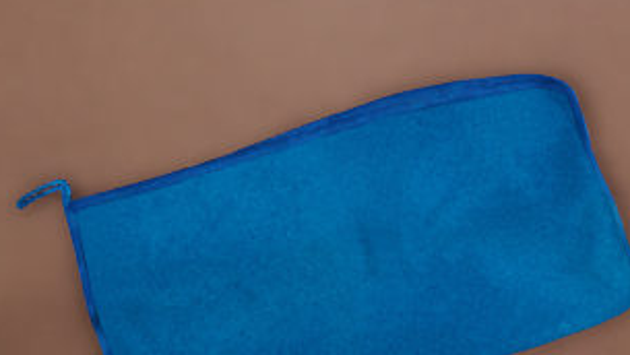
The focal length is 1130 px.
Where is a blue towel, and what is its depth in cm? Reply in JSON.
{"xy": [498, 265], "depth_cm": 62.2}
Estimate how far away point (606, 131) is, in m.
0.62
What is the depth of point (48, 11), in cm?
63.1
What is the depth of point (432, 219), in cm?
62.2
